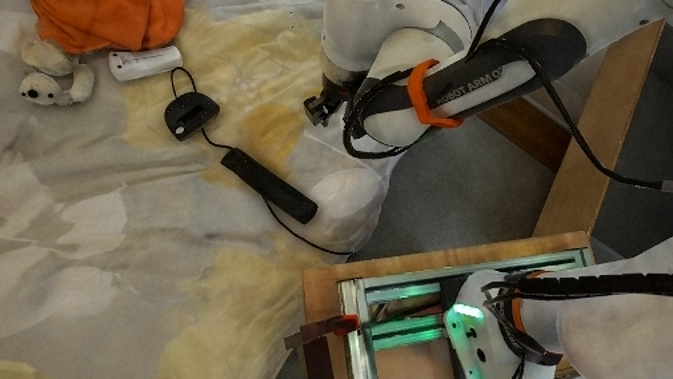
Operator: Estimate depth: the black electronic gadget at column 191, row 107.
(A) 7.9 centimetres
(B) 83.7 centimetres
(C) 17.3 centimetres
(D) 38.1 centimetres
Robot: (B) 83.7 centimetres
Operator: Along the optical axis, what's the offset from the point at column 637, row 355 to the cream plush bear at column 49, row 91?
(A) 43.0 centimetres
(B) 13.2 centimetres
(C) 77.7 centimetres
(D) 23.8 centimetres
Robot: (A) 43.0 centimetres
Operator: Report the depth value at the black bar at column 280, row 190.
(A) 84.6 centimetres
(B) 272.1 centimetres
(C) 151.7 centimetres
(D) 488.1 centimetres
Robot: (A) 84.6 centimetres
